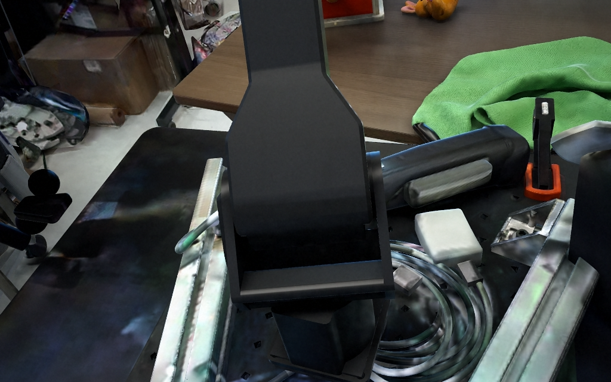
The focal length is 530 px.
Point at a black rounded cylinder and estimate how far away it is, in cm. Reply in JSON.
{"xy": [494, 160], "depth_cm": 44.4}
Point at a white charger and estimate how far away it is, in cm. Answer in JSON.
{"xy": [446, 245], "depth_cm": 40.9}
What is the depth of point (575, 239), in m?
0.357
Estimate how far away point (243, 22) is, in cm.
26.1
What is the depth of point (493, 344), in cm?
32.8
